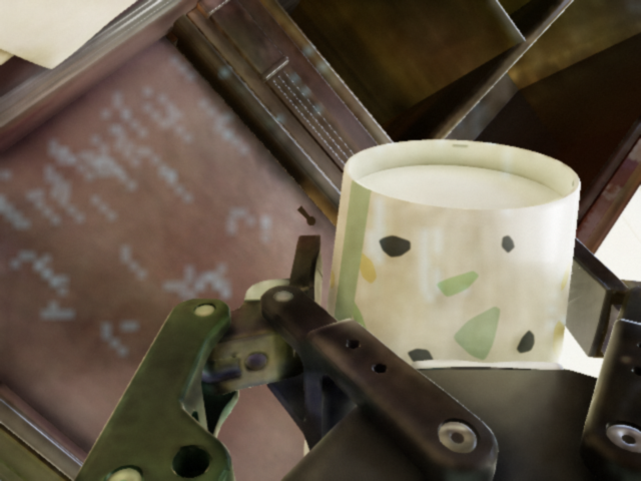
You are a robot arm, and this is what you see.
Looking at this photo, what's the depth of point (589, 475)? ~75 mm
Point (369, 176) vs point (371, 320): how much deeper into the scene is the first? ~26 mm
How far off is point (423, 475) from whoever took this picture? ~75 mm
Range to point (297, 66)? ~243 mm
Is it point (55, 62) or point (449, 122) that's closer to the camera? point (55, 62)
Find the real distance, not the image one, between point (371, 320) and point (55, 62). ~135 mm
